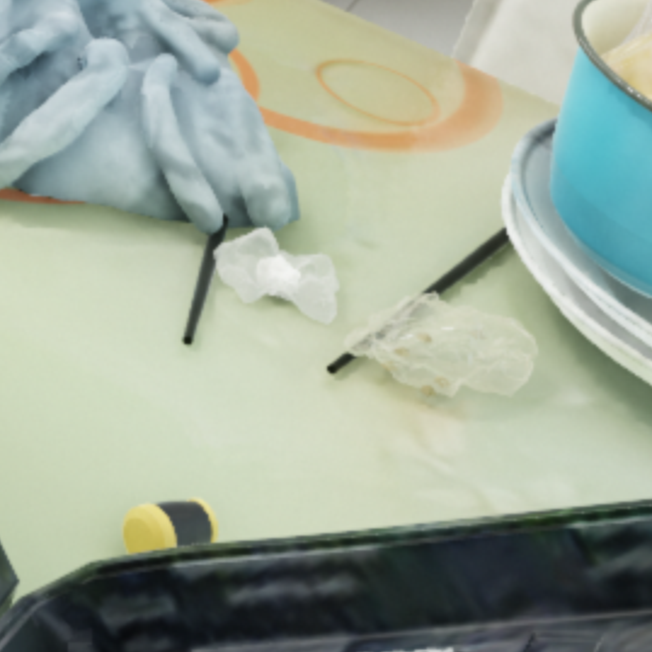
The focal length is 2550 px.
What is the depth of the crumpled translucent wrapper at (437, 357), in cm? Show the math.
True size ≈ 3.2 cm
Edges: (426, 394), (453, 307)
Size in the image = √((453 - 426)² + (394 - 307)²) = 91 px
Distance from the camera = focal length · true size / size in the image = 2550 · 3.2 / 91 = 89.7 cm
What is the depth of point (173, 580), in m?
0.667
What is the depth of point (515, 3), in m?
1.602
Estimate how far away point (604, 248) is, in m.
0.939
